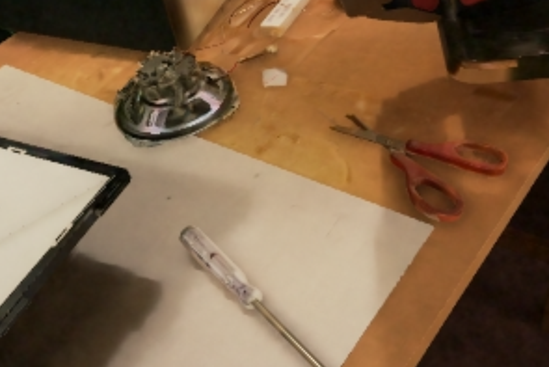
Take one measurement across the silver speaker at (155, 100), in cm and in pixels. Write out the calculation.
Actual span ≈ 12.0 cm
Endpoints: (113, 111), (232, 81)
Span in pixels = √((232 − 113)² + (111 − 81)²) = 123 px
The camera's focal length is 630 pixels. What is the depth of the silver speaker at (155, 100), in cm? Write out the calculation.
Depth = focal length × actual span ÷ span in pixels = 630 × 12.0 ÷ 123 = 61.5 cm
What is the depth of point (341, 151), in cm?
50.8
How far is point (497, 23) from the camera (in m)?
0.478
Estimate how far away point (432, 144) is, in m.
0.479
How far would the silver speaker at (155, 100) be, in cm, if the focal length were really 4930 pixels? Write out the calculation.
Depth = focal length × actual span ÷ span in pixels = 4930 × 12.0 ÷ 123 = 481.0 cm
